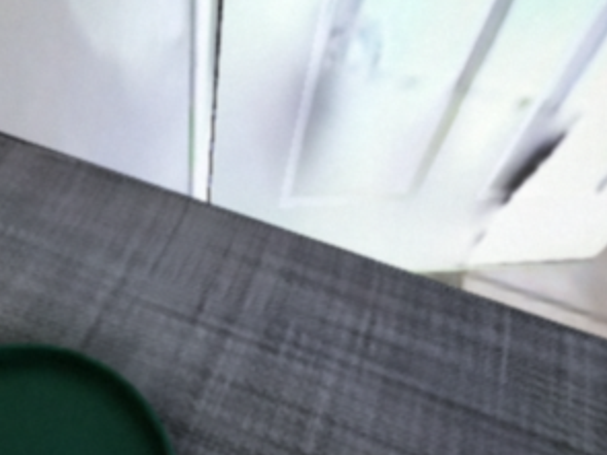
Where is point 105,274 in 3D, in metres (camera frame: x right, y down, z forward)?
(-0.061, 0.015, 0.166)

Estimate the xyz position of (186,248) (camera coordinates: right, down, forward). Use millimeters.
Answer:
(-38, 7, 178)

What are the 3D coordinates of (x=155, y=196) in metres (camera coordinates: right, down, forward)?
(-0.051, -0.010, 0.189)

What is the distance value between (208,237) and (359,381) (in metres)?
0.063

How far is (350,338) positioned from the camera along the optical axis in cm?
16.9

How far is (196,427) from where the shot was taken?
143mm

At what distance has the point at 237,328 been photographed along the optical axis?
164 mm

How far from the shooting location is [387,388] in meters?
0.161

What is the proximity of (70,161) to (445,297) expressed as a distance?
0.132m

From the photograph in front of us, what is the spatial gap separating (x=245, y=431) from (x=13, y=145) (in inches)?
5.18

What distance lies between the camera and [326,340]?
0.547 feet

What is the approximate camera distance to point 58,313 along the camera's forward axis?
155 millimetres

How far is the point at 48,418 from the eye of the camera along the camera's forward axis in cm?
13.4

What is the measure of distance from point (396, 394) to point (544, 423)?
0.038m

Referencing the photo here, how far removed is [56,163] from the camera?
190 mm

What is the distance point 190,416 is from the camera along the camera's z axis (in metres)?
0.144
